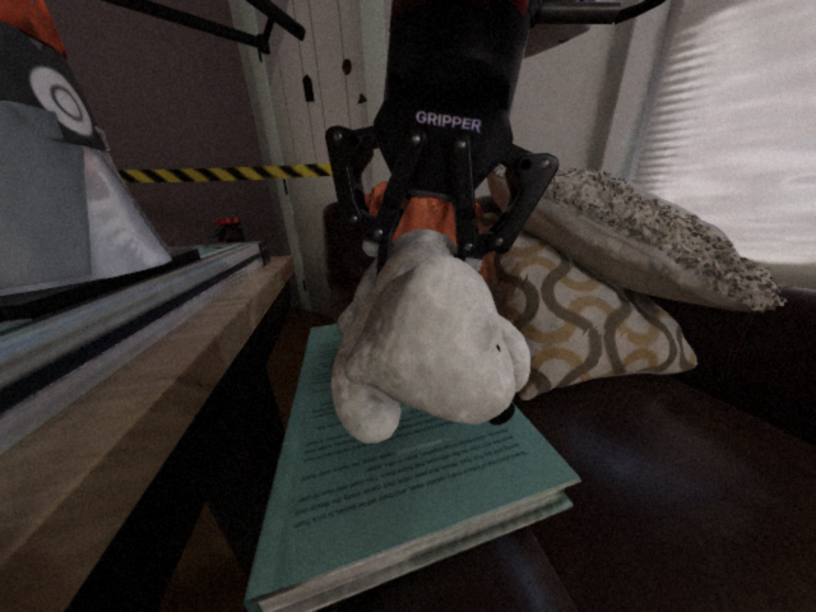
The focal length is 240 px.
The real-world width of the white teddy bear is close to 11 cm.
In camera coordinates, the white teddy bear has a depth of 10 cm.
